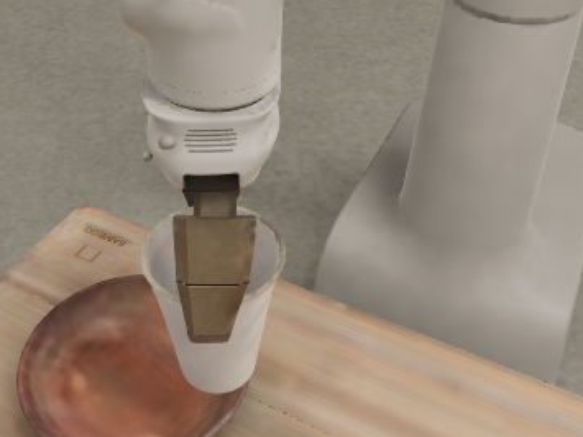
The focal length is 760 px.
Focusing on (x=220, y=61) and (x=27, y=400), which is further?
(x=27, y=400)

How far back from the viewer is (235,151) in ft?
1.451

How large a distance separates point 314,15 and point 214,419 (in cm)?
179.9

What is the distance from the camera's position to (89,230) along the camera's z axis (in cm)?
87.7

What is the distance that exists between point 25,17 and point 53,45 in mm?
219

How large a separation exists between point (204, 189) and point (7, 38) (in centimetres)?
189.6

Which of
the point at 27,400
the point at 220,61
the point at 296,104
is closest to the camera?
the point at 220,61

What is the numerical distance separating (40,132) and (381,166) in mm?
920

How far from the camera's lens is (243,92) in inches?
16.73

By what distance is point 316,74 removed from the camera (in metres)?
2.017

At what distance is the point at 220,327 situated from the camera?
0.508 meters

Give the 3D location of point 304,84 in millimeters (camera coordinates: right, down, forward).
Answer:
(34, -350, 1978)

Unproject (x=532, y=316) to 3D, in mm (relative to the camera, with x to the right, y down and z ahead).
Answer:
(322, 129, 1074)

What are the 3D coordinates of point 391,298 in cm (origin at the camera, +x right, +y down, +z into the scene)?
(14.2, 11.3, 112.4)

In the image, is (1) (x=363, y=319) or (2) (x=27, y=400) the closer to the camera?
(2) (x=27, y=400)

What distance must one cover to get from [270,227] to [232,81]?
18.1cm

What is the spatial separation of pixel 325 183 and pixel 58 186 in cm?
58.6

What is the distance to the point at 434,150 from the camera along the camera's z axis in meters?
0.993

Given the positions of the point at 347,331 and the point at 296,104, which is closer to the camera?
the point at 347,331

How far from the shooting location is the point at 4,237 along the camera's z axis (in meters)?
1.503

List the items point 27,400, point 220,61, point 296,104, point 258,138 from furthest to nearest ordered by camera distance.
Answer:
point 296,104
point 27,400
point 258,138
point 220,61

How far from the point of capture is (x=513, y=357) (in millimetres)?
1099

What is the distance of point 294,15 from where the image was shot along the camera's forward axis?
227.7 centimetres
